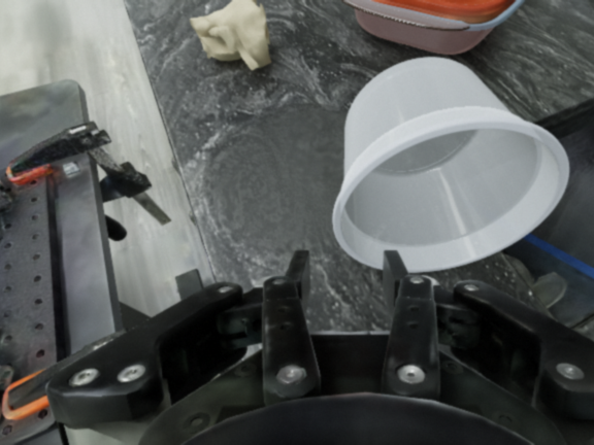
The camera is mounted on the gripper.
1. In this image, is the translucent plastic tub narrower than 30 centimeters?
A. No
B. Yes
B. Yes
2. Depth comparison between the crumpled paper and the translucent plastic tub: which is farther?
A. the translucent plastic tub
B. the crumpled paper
B. the crumpled paper
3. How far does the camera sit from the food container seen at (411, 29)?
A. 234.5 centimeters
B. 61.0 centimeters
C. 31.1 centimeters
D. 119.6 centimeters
C. 31.1 centimeters
